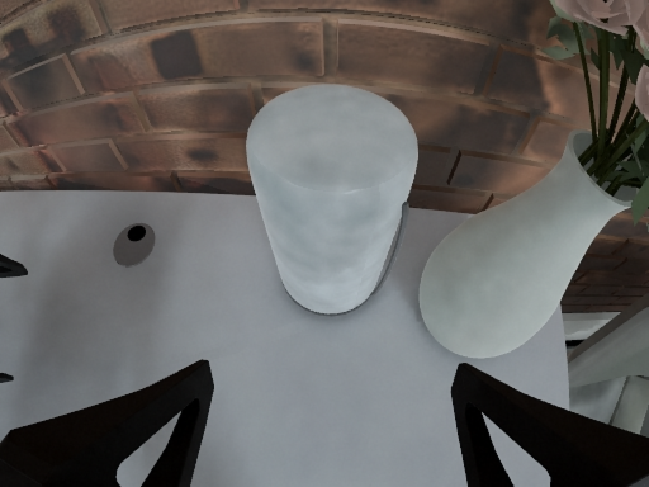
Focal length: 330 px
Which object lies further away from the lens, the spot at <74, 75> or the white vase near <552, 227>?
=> spot at <74, 75>
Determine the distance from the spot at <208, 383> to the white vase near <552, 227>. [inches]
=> 6.9
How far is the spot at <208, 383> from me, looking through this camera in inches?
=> 4.2
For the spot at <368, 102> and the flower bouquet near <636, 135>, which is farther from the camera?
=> spot at <368, 102>
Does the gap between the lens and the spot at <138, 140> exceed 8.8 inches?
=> Yes
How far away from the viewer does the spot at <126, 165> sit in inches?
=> 13.9
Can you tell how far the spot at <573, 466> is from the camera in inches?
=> 1.6
